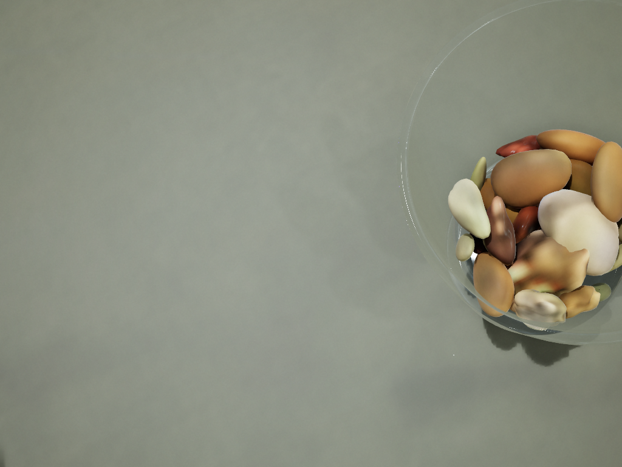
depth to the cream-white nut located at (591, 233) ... 27 centimeters
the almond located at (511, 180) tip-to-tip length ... 2 centimeters
